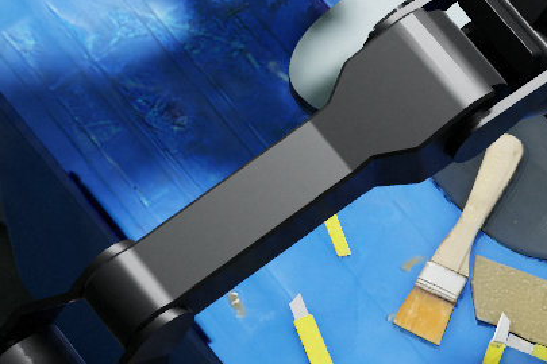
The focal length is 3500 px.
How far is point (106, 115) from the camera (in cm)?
223.0
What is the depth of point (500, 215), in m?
2.21
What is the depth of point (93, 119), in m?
2.23
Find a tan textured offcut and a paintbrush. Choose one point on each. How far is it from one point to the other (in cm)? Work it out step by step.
Tan textured offcut: at (535, 309), depth ≈ 217.8 cm
Paintbrush: at (426, 322), depth ≈ 216.8 cm
Difference across the image ≈ 6.9 cm
Depth difference = 217.8 − 216.8 = 1.0 cm
Distance = √(difference across the image² + depth difference²) = √(6.9² + 1.0²) = 7.0 cm
